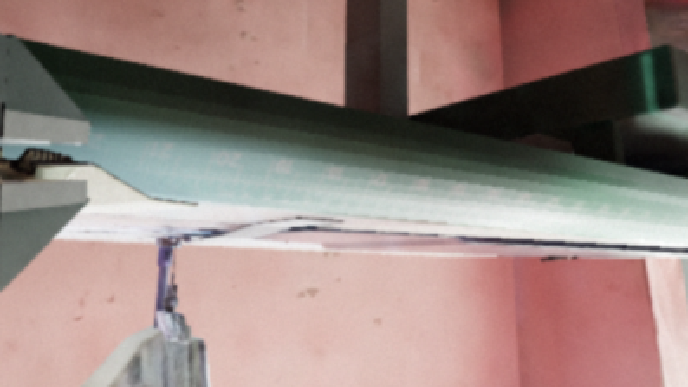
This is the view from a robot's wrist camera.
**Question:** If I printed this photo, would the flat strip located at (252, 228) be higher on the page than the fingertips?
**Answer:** no

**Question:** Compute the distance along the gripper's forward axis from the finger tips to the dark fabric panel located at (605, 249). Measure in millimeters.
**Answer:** around 305 millimeters

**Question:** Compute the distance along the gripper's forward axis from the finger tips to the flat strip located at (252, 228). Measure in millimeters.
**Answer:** around 164 millimeters

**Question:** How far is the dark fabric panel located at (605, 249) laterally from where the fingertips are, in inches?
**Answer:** right 10 inches

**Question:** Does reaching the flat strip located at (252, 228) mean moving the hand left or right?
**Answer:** right

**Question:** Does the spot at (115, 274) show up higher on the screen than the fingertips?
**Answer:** no

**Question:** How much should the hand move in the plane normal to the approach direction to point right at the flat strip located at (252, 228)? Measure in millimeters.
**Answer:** right 21 millimeters, down 34 millimeters

